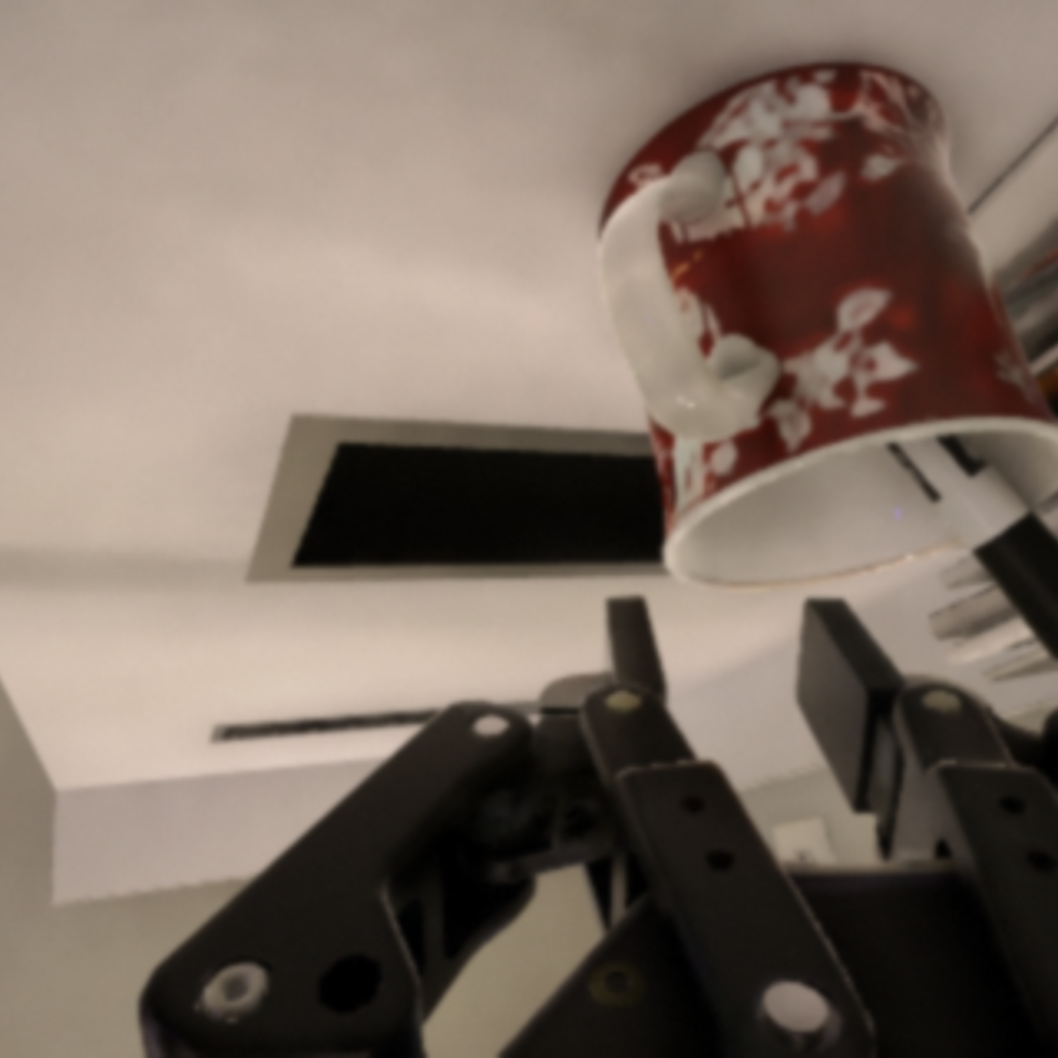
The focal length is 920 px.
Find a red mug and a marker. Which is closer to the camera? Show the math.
Red mug: at (755, 236), depth ~ 19.4 cm
Marker: at (963, 507), depth ~ 21.6 cm
Depths: 19.4 < 21.6
Answer: red mug
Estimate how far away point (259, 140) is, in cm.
19.8
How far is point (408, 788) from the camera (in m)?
0.107
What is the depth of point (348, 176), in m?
0.212
